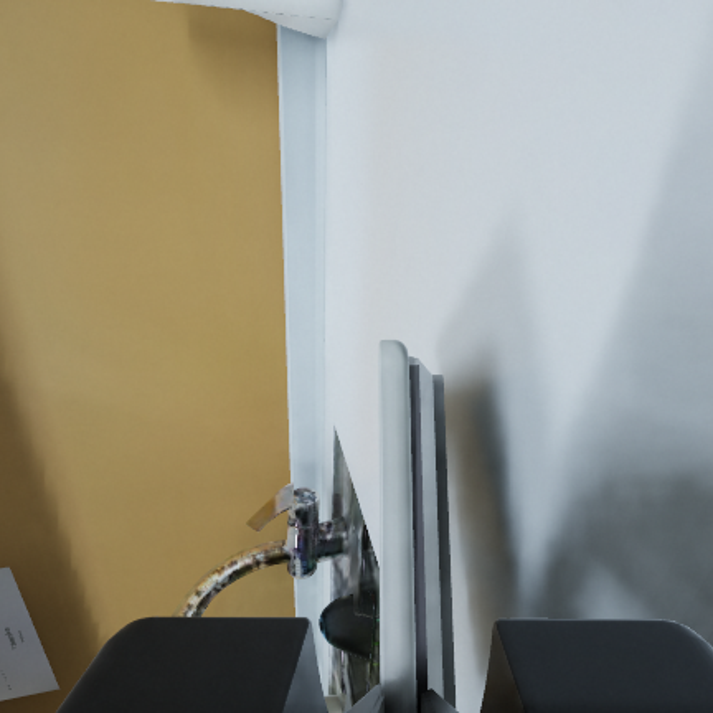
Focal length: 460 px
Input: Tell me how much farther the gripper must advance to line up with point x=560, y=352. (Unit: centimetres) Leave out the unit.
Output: 3.9
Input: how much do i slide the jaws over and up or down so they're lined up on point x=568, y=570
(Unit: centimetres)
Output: 5.4 to the right / 2.6 up
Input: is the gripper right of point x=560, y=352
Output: No.
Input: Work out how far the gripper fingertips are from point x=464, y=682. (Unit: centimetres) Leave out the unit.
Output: 13.0
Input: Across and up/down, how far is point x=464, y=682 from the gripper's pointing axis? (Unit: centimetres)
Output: 3.5 to the right / 9.2 down
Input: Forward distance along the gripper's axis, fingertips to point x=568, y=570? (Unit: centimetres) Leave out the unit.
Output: 2.4
